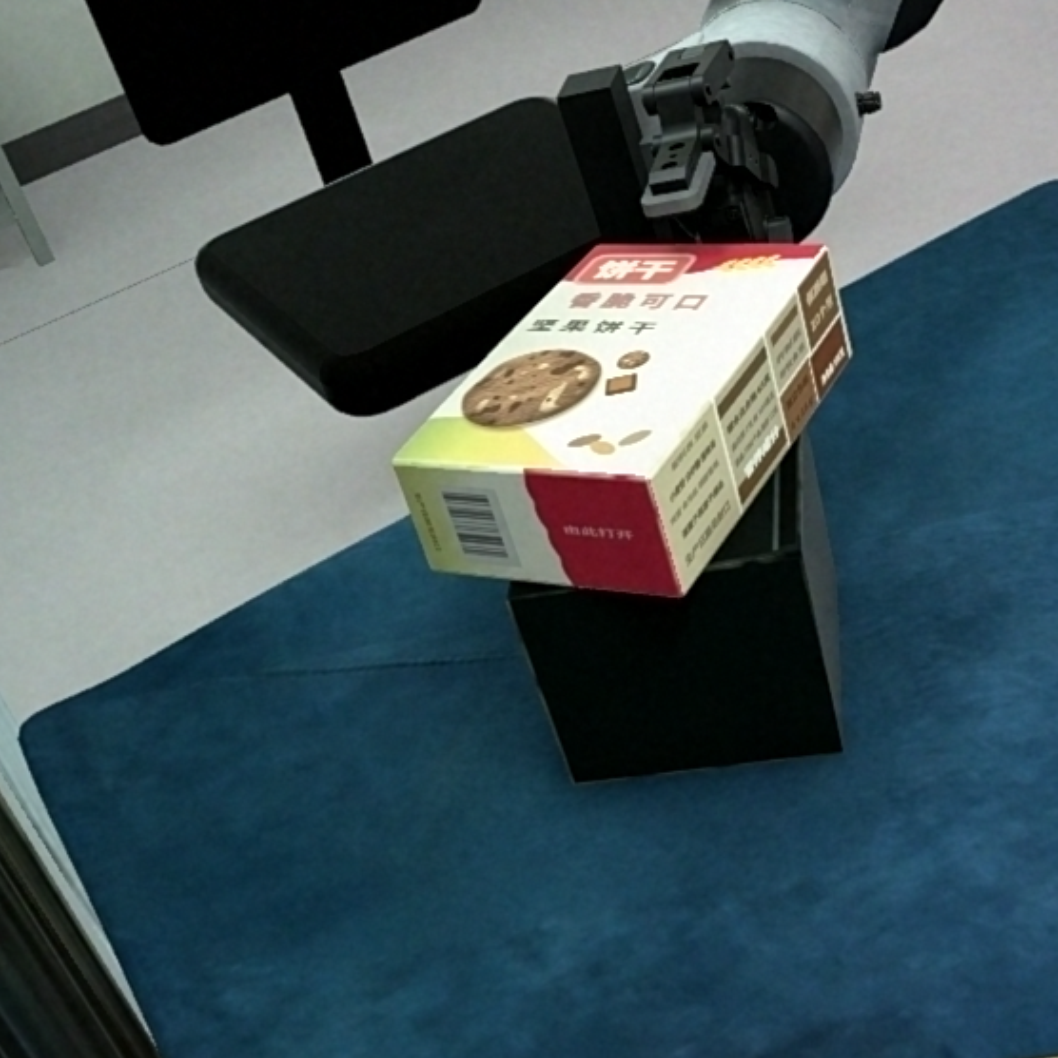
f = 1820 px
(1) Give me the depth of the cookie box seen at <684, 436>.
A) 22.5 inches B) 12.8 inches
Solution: A
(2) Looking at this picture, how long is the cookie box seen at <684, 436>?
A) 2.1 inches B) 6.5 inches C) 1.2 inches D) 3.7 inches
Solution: B
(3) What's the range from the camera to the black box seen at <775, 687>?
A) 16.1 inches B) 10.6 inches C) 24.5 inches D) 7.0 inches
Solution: C
